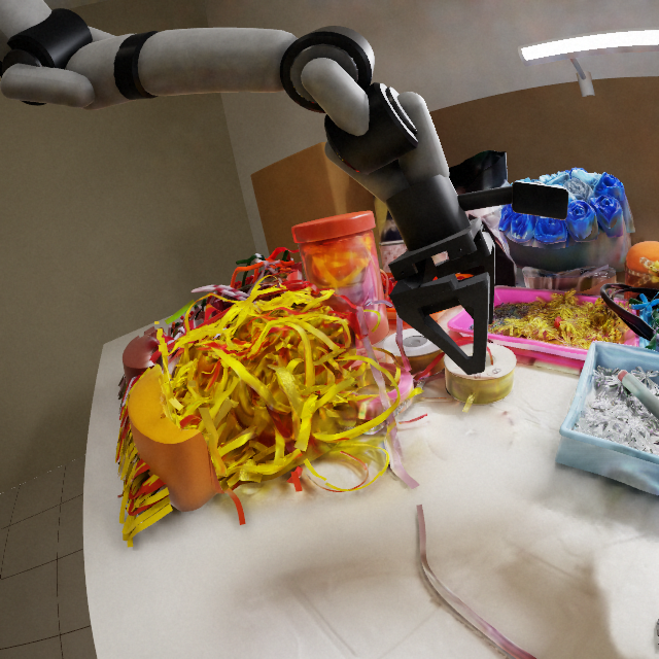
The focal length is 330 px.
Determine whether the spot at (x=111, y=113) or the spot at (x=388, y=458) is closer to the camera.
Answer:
spot at (x=388, y=458)
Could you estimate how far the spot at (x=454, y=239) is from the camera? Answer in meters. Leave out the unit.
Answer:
0.20
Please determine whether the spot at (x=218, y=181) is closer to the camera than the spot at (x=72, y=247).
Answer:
No.
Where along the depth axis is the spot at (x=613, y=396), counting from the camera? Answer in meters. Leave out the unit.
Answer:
0.19
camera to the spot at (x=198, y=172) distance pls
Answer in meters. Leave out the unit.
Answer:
1.60
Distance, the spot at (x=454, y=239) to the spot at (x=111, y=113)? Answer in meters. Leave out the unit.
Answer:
1.95
